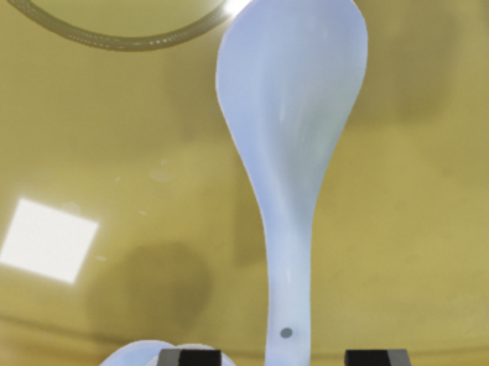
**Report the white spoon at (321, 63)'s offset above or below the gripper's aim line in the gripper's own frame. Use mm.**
Move the gripper 60 mm up.

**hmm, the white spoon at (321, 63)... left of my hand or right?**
right

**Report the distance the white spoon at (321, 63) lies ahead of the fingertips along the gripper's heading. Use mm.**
Something like 63 mm.

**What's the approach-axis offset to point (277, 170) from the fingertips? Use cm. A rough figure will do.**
Around 6 cm forward.

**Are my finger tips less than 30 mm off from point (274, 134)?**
No.

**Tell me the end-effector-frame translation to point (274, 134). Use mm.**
The gripper should go 2 mm left, 38 mm up and 63 mm forward.

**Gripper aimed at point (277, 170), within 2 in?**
Yes.

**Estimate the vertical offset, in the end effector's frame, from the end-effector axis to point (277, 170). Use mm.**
Go 26 mm up.

